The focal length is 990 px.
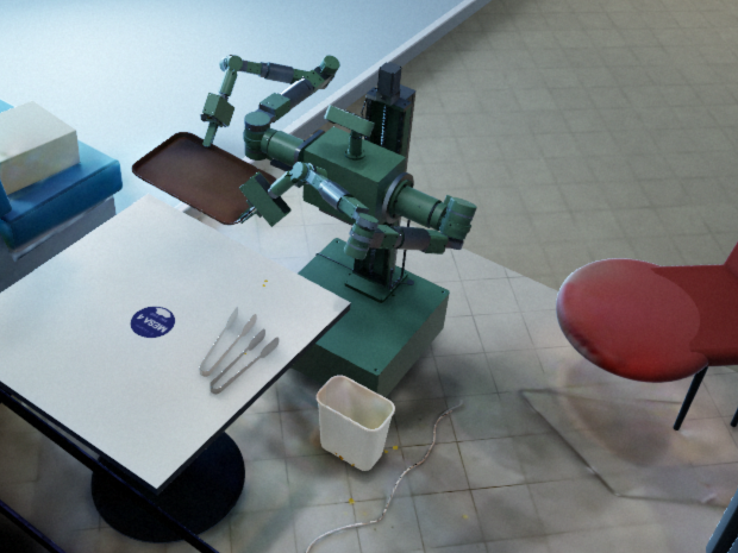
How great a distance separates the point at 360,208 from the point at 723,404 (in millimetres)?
1767

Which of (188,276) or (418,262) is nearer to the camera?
(188,276)

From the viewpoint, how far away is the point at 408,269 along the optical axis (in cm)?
408.9

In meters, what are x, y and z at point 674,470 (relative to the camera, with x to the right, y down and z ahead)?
(1.059, 0.673, 3.429)

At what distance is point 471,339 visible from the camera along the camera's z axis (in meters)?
3.822

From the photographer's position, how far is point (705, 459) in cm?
347.1

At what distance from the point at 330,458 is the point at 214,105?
1241 millimetres

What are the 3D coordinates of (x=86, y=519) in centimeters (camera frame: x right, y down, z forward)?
(-88.9, 76.4, 314.2)

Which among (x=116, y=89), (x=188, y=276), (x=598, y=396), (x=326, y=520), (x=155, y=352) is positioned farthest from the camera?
(x=116, y=89)

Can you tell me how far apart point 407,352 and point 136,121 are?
1861 millimetres

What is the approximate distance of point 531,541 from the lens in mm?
3185

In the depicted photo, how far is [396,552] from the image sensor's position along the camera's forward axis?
10.255 feet

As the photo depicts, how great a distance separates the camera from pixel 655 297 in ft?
11.008

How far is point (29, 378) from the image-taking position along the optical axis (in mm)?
2587

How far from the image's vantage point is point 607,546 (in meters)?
3.190

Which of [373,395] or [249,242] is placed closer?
[373,395]

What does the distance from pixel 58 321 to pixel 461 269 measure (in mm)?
1852
